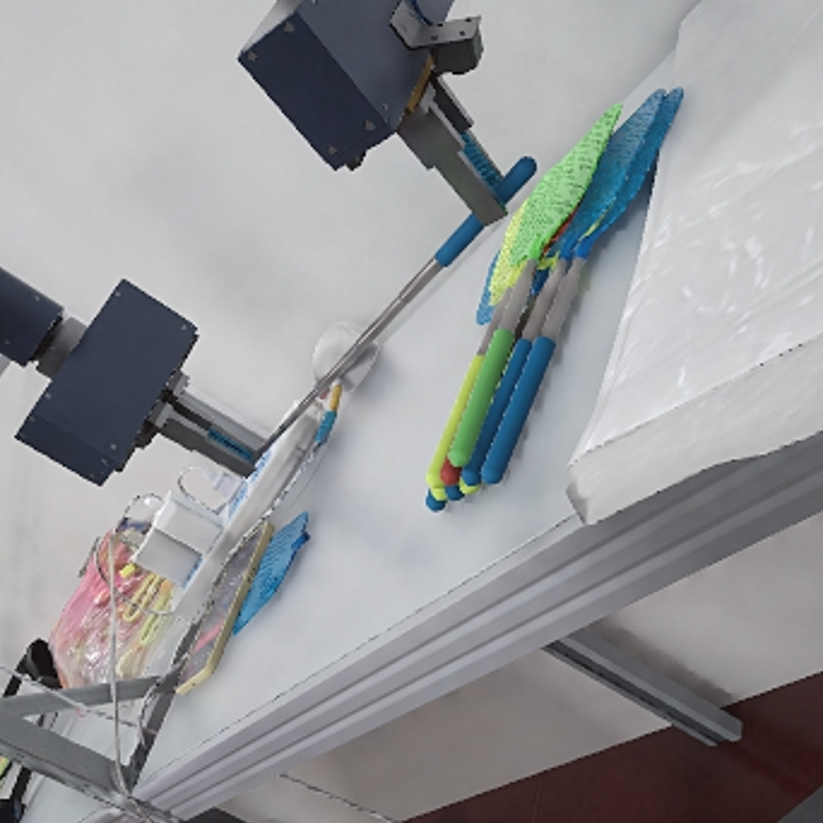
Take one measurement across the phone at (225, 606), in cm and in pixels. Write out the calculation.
Real size ~ 16.6 cm
Edge pixels: (188, 692), (262, 524)
Size in pixels = sqrt((262 - 188)**2 + (692 - 524)**2) = 184 px
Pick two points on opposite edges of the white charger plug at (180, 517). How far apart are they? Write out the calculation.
Real size ~ 7.6 cm
Edge pixels: (147, 498), (216, 538)
Size in pixels = sqrt((216 - 147)**2 + (538 - 498)**2) = 80 px
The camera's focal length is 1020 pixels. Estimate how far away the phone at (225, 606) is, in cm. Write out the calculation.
Depth = focal length * real size / size in pixels = 1020 * 16.6 / 184 = 92.0 cm
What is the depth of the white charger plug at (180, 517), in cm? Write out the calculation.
Depth = focal length * real size / size in pixels = 1020 * 7.6 / 80 = 96.9 cm
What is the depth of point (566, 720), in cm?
154.2
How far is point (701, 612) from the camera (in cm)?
125.4
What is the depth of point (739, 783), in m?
1.30
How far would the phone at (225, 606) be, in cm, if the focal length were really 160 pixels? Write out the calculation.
Depth = focal length * real size / size in pixels = 160 * 16.6 / 184 = 14.4 cm
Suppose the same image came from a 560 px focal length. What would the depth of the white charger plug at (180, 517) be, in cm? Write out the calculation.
Depth = focal length * real size / size in pixels = 560 * 7.6 / 80 = 53.2 cm
